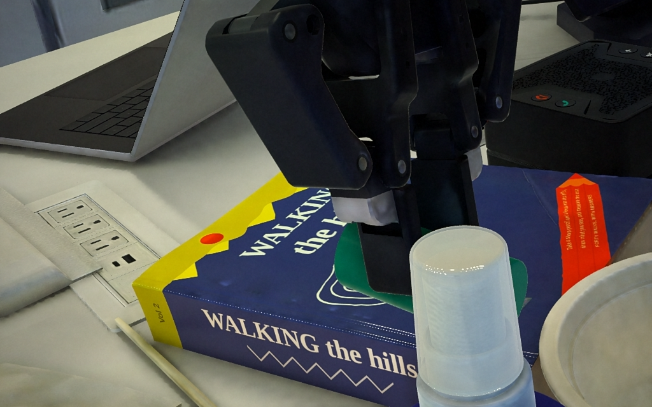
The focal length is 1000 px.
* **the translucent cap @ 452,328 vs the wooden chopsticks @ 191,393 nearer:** The translucent cap
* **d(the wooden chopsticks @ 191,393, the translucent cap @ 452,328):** 32 cm
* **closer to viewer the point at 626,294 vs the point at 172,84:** The point at 626,294
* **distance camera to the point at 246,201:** 63 cm
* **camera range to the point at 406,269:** 32 cm
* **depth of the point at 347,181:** 29 cm
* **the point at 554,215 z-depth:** 54 cm
